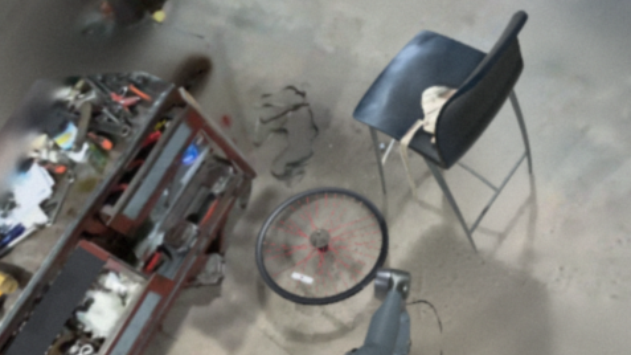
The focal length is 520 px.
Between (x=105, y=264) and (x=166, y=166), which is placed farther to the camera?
(x=166, y=166)

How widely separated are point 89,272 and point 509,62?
5.024 ft

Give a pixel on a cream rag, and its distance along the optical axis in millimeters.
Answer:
(435,97), 1706 millimeters

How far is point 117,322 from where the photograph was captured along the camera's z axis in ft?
5.420

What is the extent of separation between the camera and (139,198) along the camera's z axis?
184.8 centimetres

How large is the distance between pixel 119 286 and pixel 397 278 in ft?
2.959

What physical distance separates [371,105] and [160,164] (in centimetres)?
78.4

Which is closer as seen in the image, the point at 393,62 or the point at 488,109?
the point at 488,109

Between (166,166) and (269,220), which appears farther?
(269,220)

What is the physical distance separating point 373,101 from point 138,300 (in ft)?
3.275

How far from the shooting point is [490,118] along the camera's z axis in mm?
1619

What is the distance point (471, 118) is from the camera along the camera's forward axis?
1.540 m

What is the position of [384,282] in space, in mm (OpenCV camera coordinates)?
(214, 327, 1607)

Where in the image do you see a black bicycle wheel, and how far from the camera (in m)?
[371, 274], 2.145 m

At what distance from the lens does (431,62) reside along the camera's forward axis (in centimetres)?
179.3

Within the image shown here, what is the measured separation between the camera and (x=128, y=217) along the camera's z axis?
1837mm

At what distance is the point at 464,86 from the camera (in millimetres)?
1300

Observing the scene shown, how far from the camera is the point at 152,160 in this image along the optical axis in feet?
6.039

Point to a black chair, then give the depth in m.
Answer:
(447,69), 1.766 m

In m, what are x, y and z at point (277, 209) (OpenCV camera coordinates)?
(-0.181, 0.153, 2.457)
